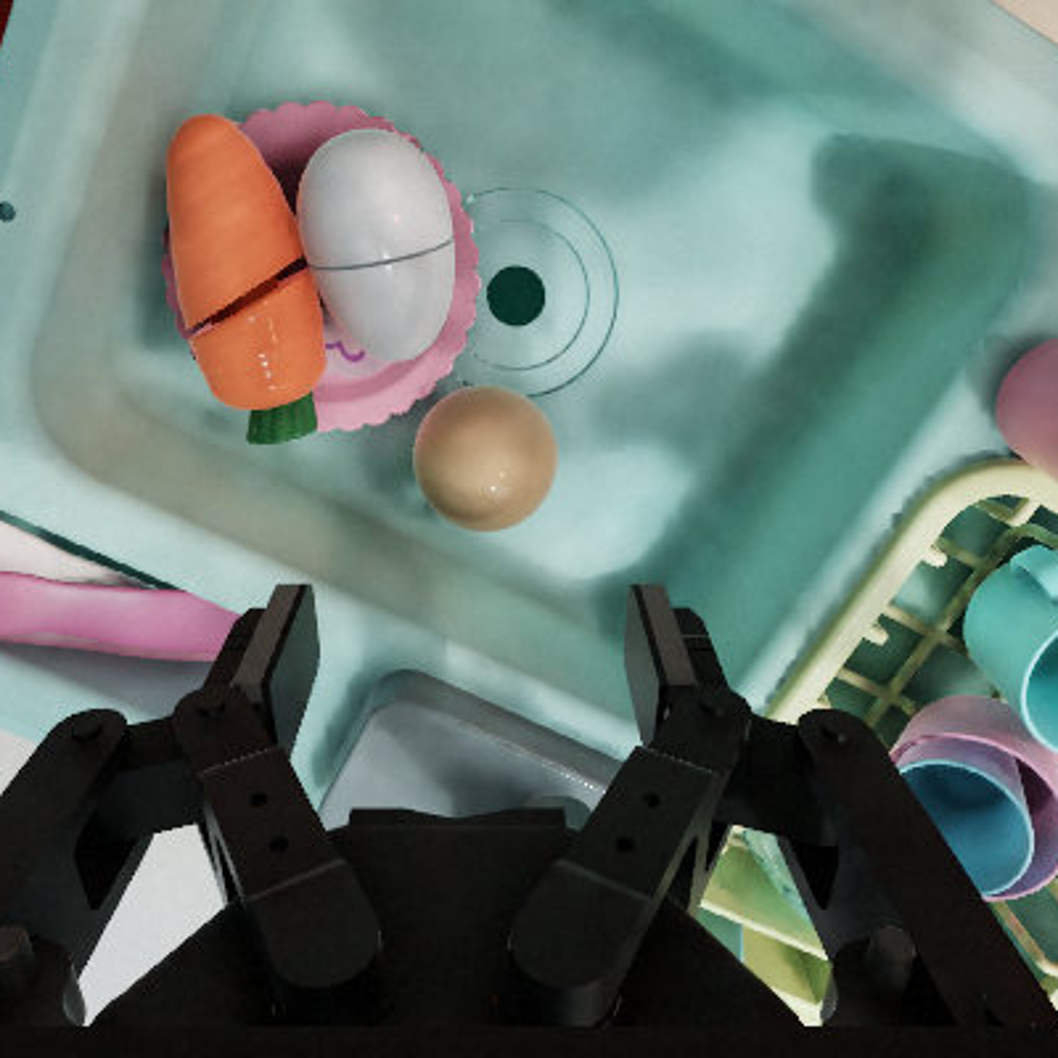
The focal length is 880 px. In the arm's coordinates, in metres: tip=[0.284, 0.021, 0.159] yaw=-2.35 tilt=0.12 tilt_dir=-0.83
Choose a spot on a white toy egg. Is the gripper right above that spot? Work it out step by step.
White toy egg: pixel (366, 223)
Spot straight below the gripper: (476, 520)
Error right in the image ≈ -0.026 m
Error up in the image ≈ 0.080 m
Image right, in the arm's axes = (cos(yaw), sin(yaw)) = (cos(-2.35), sin(-2.35)) = (-0.703, -0.711)
Image up, in the arm's axes = (-sin(yaw), cos(yaw)) = (0.711, -0.703)
Move = error right · image right + error up · image up = -0.026 · (-0.703, -0.711) + 0.080 · (0.711, -0.703) = (0.075, -0.038) m
Goal = tip + move = (0.284, 0.021) + (0.075, -0.038) = (0.359, -0.017) m
Length of the move = √(0.075² + (-0.038)²) = 0.084 m
Lined up (within 0.02 m)? 0.084 ≥ 0.02, so no
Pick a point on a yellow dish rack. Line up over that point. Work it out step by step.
Yellow dish rack: pixel (927, 519)
Spot straight below the gripper: (476, 520)
Error right in the image ≈ 0.112 m
Error up in the image ≈ 0.011 m
Image right, in the arm's axes = (cos(yaw), sin(yaw)) = (cos(-2.35), sin(-2.35)) = (-0.703, -0.711)
Image up, in the arm's axes = (-sin(yaw), cos(yaw)) = (0.711, -0.703)
Move = error right · image right + error up · image up = 0.112 · (-0.703, -0.711) + 0.011 · (0.711, -0.703) = (-0.071, -0.087) m
Goal = tip + move = (0.284, 0.021) + (-0.071, -0.087) = (0.213, -0.066) m
Length of the move = √((-0.071)² + (-0.087)²) = 0.112 m
Lined up to begin with (within 0.02 m)? 0.112 ≥ 0.02, so no
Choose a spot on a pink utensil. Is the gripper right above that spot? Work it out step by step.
Pink utensil: pixel (130, 651)
Spot straight below the gripper: (476, 520)
Error right in the image ≈ -0.103 m
Error up in the image ≈ -0.040 m
Image right, in the arm's axes = (cos(yaw), sin(yaw)) = (cos(-2.35), sin(-2.35)) = (-0.703, -0.711)
Image up, in the arm's axes = (-sin(yaw), cos(yaw)) = (0.711, -0.703)
Move = error right · image right + error up · image up = -0.103 · (-0.703, -0.711) + (-0.040) · (0.711, -0.703) = (0.044, 0.101) m
Goal = tip + move = (0.284, 0.021) + (0.044, 0.101) = (0.328, 0.122) m
Length of the move = √(0.044² + 0.101²) = 0.110 m
Lined up (within 0.02 m)? 0.110 ≥ 0.02, so no
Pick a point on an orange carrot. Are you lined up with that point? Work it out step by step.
Orange carrot: pixel (207, 170)
Spot straight below the gripper: (476, 520)
Error right in the image ≈ -0.066 m
Error up in the image ≈ 0.092 m
Image right, in the arm's axes = (cos(yaw), sin(yaw)) = (cos(-2.35), sin(-2.35)) = (-0.703, -0.711)
Image up, in the arm's axes = (-sin(yaw), cos(yaw)) = (0.711, -0.703)
Move = error right · image right + error up · image up = -0.066 · (-0.703, -0.711) + 0.092 · (0.711, -0.703) = (0.112, -0.018) m
Goal = tip + move = (0.284, 0.021) + (0.112, -0.018) = (0.396, 0.003) m
Length of the move = √(0.112² + (-0.018)²) = 0.113 m
Lined up (within 0.02 m)? 0.113 ≥ 0.02, so no
